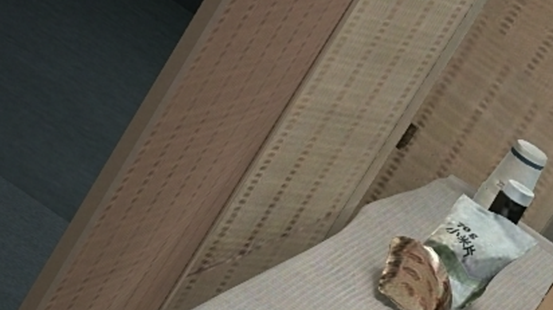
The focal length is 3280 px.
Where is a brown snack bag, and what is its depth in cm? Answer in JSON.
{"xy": [420, 265], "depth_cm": 416.8}
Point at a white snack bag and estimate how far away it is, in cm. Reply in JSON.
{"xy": [481, 238], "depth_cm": 424.4}
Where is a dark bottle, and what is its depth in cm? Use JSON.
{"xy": [510, 205], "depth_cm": 426.6}
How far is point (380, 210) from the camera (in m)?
4.476
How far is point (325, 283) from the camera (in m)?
4.046
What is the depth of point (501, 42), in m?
4.888
